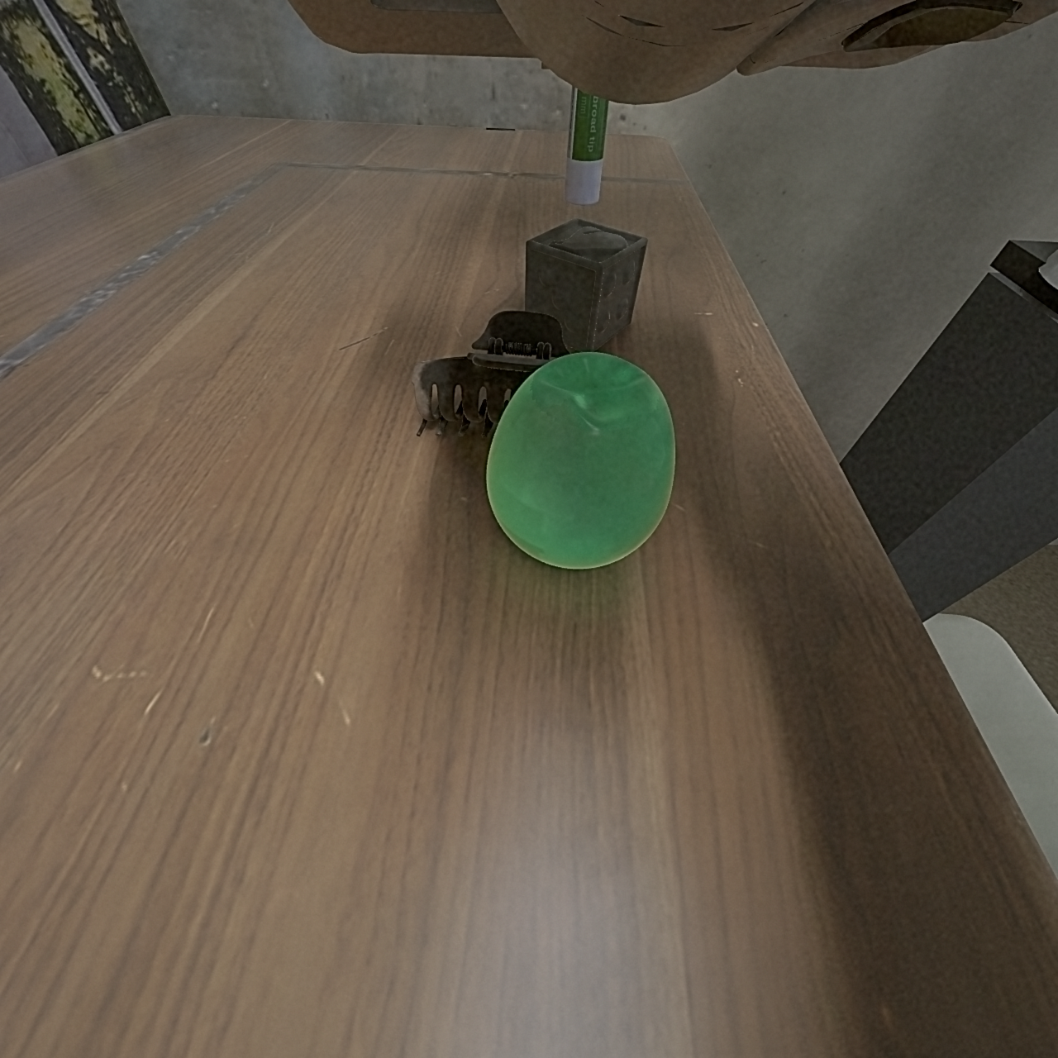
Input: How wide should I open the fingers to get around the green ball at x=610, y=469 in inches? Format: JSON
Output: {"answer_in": 2.4}
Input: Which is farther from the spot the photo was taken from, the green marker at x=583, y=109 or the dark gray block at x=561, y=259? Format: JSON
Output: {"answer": "dark gray block"}
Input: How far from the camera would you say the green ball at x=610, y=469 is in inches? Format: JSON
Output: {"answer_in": 5.1}
